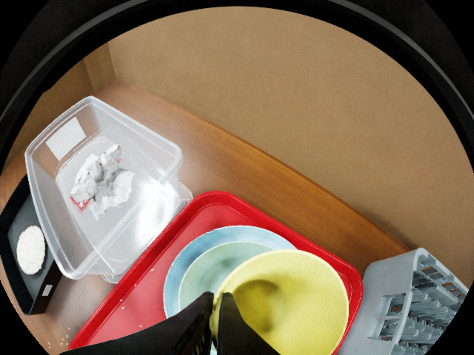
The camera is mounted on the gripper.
Between the white crumpled tissue at (x=92, y=183) and the clear plastic bin at (x=136, y=220), the end-of-arm tool is nearest to the clear plastic bin.
